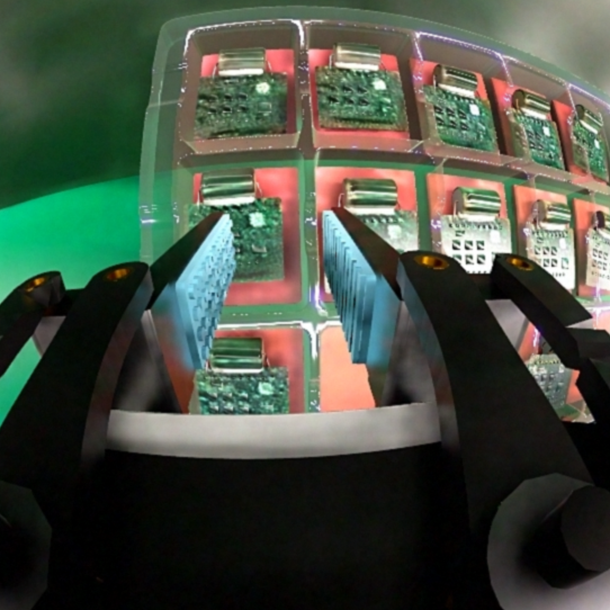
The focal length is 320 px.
The image puts the point at (375, 377) at a depth of 6.3 cm.
The image puts the green circuit board at (256, 89) at a depth of 15.1 cm.
The image puts the point at (401, 101) at a depth of 15.6 cm.
